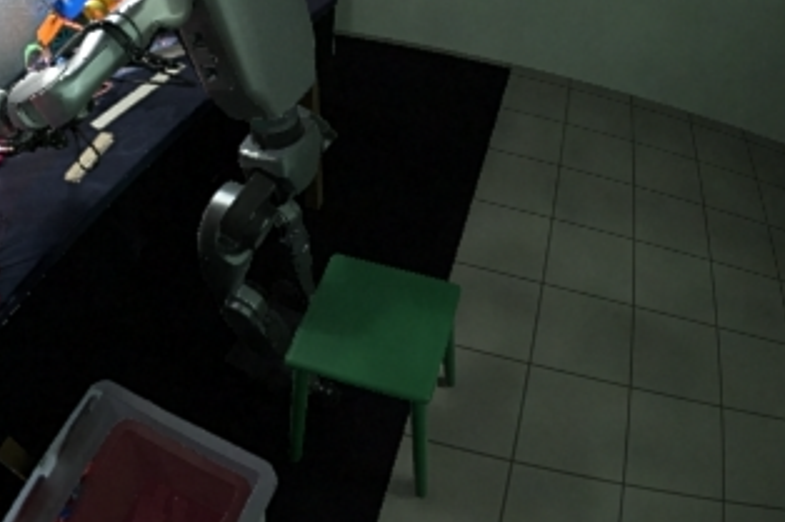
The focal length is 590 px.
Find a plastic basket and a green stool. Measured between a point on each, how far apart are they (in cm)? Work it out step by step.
Plastic basket: pixel (28, 518), depth ≈ 71.8 cm
Green stool: pixel (366, 338), depth ≈ 108.0 cm
Difference across the image ≈ 59.3 cm
Depth difference = 108.0 - 71.8 = 36.2 cm
Total distance = √(difference across the image² + depth difference²) = √(59.3² + 36.2²) = 69.5 cm
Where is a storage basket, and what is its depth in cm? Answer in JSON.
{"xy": [131, 453], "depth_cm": 88.3}
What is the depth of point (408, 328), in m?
1.106
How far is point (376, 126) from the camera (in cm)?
221.9
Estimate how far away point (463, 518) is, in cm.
130.7
